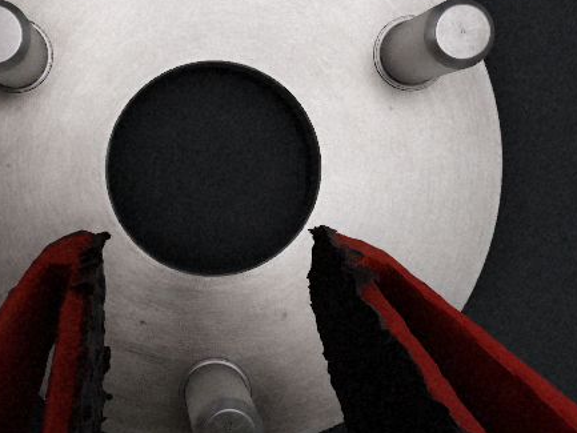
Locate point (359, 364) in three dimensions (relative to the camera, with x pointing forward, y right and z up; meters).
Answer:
(0.081, 0.007, -0.017)

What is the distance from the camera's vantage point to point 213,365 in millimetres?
161

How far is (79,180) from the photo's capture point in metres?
0.153

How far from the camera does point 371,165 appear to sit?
16.8cm

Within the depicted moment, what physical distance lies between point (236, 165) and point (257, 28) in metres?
0.033

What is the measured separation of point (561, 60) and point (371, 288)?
12.4 cm

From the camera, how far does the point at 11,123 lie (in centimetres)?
14.8

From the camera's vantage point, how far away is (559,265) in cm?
18.9

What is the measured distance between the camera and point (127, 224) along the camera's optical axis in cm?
16.4

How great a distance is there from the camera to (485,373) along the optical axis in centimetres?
7.5

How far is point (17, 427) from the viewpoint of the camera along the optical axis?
2.92 inches

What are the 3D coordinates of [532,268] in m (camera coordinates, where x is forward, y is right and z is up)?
(0.187, 0.058, -0.013)

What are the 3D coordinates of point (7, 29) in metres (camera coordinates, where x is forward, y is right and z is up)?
(0.123, -0.055, 0.037)

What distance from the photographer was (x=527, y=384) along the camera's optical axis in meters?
0.070
